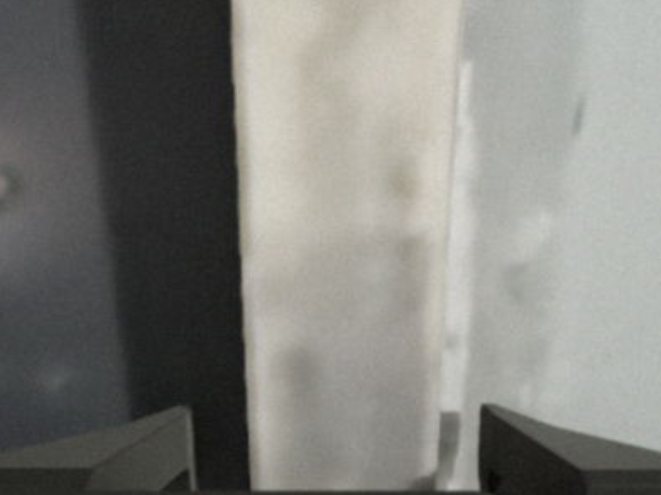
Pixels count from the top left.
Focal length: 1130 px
Input: Is the distance from the camera to point [350, 315] greater than the distance to point [178, 103]?
Output: no
Input: Point [259, 97] and point [178, 103]: distance?
Output: 66 millimeters
Input: Under 90 millimeters from the camera, point [259, 97]?
Output: no
Input: I want the one farther from the camera, point [98, 249] or point [535, 431].
Output: point [98, 249]
Input: What depth would a depth sensor at the camera report for point [509, 65]?
Output: 190 millimeters
Input: What's the distance to point [176, 377] from the camera position?
Output: 238 millimeters
